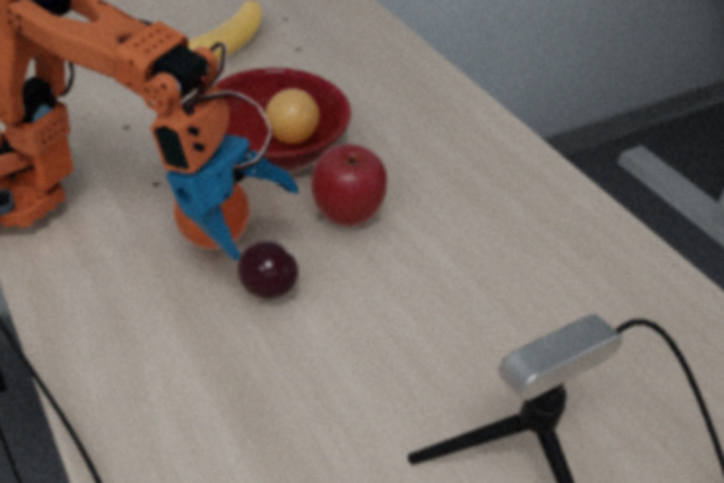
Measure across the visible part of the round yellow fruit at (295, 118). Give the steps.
Real size ~ 5.9 cm
Edge pixels: (273, 96), (311, 135)
Size in pixels = sqrt((311 - 273)**2 + (135 - 96)**2) = 54 px
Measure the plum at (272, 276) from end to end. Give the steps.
Real size ~ 5.3 cm
Edge pixels: (245, 249), (288, 292)
Size in pixels = sqrt((288 - 245)**2 + (292 - 249)**2) = 61 px
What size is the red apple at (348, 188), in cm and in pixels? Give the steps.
Real size ~ 8.0 cm
Edge pixels: (348, 143), (348, 225)
Size in pixels = 225 - 143 = 82 px
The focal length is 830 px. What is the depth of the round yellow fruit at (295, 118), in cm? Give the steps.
Distance from the camera = focal length * real size / size in pixels = 830 * 5.9 / 54 = 90.7 cm
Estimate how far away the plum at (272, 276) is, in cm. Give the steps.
Distance from the camera = focal length * real size / size in pixels = 830 * 5.3 / 61 = 72.1 cm
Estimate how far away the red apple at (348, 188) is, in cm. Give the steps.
Distance from the camera = focal length * real size / size in pixels = 830 * 8.0 / 82 = 81.0 cm
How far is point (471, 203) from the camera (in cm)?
86.9
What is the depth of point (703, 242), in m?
1.94
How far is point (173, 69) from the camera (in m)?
0.61
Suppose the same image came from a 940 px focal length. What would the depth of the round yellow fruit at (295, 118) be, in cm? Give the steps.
Distance from the camera = focal length * real size / size in pixels = 940 * 5.9 / 54 = 102.7 cm
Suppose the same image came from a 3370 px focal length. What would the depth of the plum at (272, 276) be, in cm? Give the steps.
Distance from the camera = focal length * real size / size in pixels = 3370 * 5.3 / 61 = 292.8 cm
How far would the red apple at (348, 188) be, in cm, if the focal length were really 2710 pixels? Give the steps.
Distance from the camera = focal length * real size / size in pixels = 2710 * 8.0 / 82 = 264.4 cm
